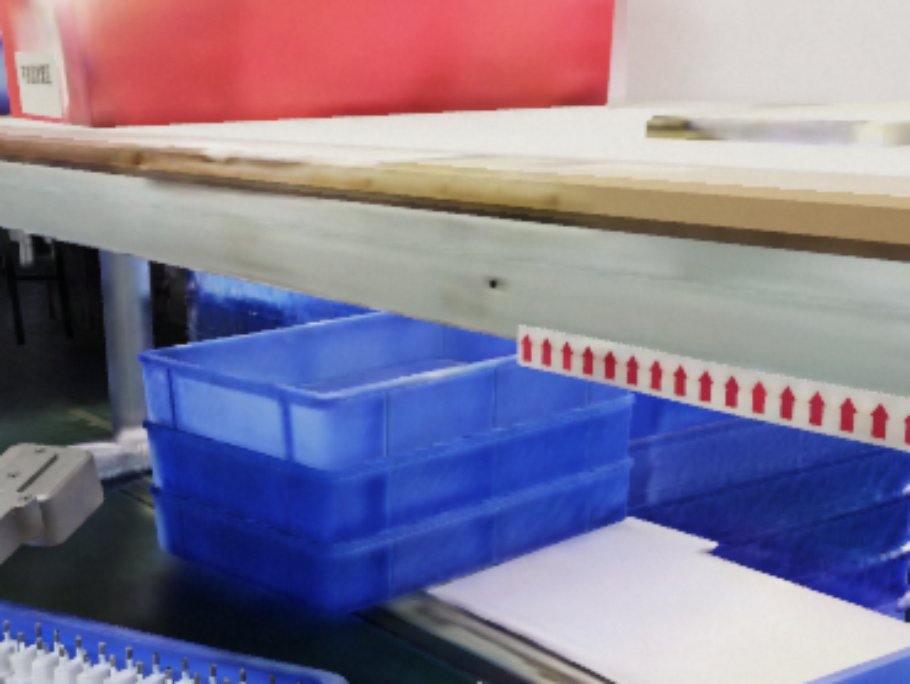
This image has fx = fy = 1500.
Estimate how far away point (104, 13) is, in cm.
80.7
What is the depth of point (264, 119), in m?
0.860
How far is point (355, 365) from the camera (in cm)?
169.9
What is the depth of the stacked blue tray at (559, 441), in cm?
156.5
